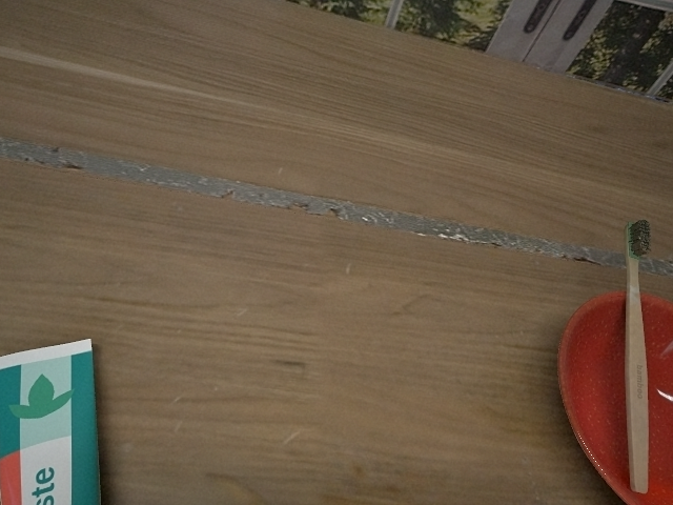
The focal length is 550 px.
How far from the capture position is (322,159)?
18.41 inches

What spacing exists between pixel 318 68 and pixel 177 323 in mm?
298

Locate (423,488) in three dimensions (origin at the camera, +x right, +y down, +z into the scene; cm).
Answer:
(5.4, 14.6, 33.7)

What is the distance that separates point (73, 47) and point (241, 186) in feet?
0.644

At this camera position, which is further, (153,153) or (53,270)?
(153,153)

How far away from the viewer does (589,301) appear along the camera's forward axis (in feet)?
1.257

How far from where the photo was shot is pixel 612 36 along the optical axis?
60.6 cm

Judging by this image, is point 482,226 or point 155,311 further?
point 482,226

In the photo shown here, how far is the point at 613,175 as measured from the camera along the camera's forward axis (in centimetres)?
55.8

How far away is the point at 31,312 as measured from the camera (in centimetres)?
33.6

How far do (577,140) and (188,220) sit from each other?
0.413 meters

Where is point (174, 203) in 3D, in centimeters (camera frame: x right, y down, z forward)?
(-12.0, -3.6, 40.6)

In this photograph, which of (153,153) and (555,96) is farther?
(555,96)

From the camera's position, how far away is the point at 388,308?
0.402m

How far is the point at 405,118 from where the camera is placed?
52.4 cm

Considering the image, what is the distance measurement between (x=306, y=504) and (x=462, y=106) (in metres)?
0.407

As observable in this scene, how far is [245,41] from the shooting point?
20.74 inches

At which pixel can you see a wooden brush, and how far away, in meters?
[633, 336], 0.378 meters
